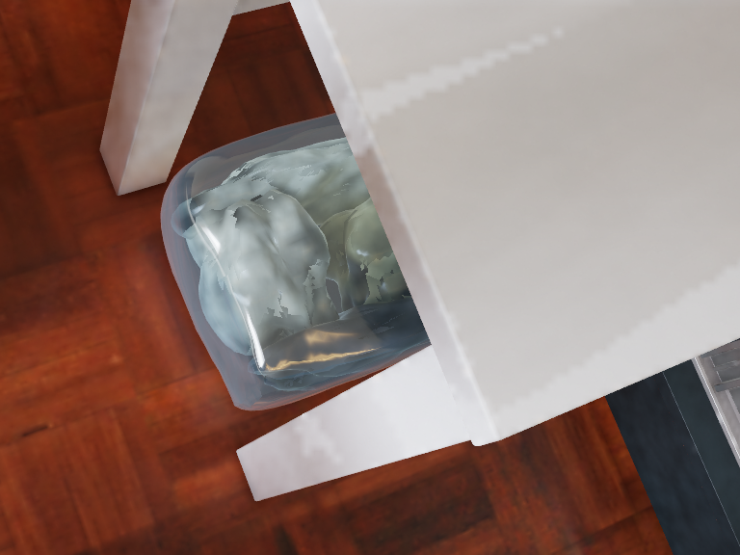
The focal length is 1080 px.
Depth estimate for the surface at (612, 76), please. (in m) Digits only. 0.442
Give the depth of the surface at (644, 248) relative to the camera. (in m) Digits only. 0.425
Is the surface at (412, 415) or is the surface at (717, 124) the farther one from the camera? surface at (412, 415)
